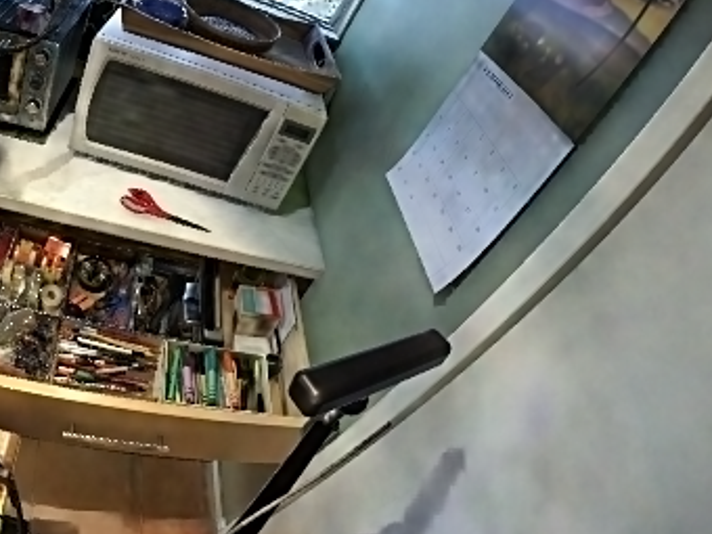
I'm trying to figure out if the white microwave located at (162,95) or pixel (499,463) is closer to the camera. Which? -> Pixel (499,463) is in front.
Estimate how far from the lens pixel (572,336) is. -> The camera is 55.9 cm from pixel (572,336).
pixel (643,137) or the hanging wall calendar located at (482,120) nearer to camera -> Pixel (643,137), I think.
